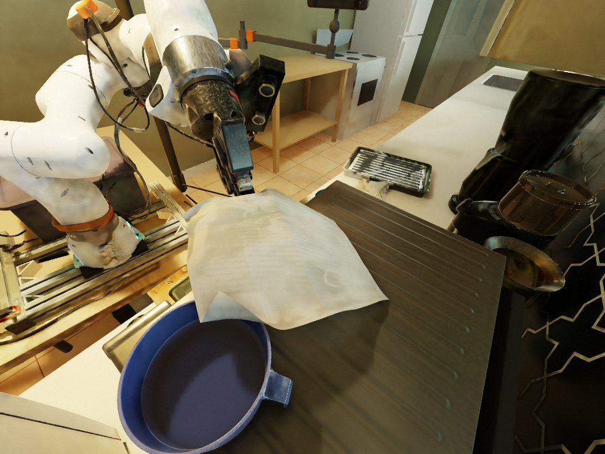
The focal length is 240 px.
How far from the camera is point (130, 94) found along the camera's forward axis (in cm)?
67.0

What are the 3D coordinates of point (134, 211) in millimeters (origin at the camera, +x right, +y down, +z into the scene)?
(-623, -58, 896)

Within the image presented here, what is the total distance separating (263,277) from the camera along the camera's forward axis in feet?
0.753

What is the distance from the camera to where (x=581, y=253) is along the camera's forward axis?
470 mm

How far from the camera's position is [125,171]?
2.585 ft

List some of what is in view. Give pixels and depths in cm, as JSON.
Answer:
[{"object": "rectangular slatted rack", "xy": [373, 169], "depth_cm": 97.5}, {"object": "dark rectangular tray", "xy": [425, 187], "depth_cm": 92.6}, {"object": "white cloth", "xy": [230, 272], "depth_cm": 22.8}]

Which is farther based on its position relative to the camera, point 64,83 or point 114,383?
point 64,83

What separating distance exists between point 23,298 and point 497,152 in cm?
135.9

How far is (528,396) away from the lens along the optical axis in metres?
0.386

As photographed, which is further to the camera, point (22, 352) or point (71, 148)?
point (22, 352)

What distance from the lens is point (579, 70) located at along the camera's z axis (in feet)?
1.697

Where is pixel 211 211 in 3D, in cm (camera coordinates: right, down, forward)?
(-10.2, -1.7, 27.1)

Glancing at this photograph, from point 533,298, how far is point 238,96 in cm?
72.0

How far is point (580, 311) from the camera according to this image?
38.7 cm

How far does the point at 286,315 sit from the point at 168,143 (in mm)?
1032

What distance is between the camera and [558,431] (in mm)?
308

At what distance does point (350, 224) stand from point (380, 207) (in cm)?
7.8

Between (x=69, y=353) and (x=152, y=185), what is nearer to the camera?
(x=152, y=185)
